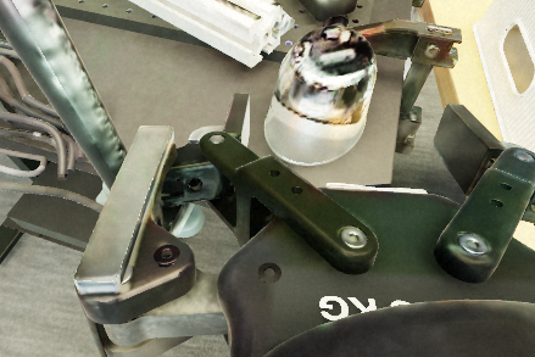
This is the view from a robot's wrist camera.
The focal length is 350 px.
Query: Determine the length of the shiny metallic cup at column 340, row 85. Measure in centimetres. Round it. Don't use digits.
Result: Ten centimetres
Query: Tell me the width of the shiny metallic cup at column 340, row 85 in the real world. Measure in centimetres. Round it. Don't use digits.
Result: Six centimetres
